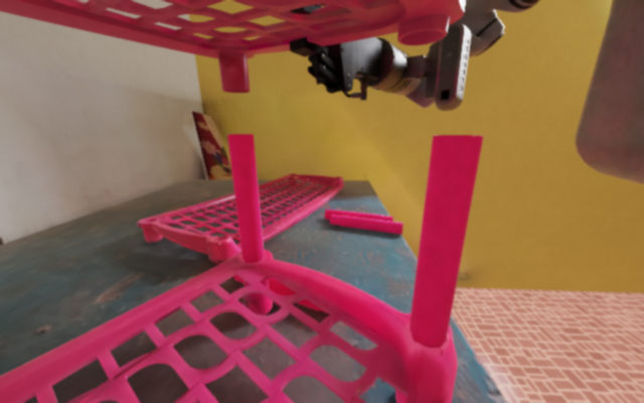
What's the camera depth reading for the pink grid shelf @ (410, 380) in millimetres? Approx. 175 millimetres.
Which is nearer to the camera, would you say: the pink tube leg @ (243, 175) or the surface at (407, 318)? The surface at (407, 318).
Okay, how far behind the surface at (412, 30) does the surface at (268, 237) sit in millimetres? Approx. 352 millimetres.
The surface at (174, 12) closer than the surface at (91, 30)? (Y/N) Y.
